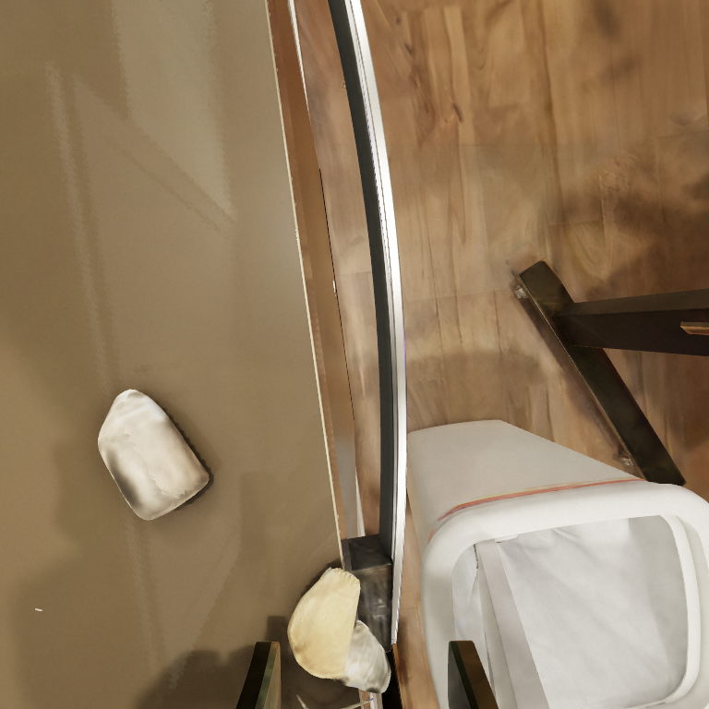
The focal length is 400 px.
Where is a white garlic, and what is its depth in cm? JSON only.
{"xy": [135, 435], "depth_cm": 11.9}
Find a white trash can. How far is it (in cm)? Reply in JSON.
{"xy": [434, 452], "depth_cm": 82.3}
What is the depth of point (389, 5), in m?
1.005
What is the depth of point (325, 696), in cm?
14.1
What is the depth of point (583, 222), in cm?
104.3
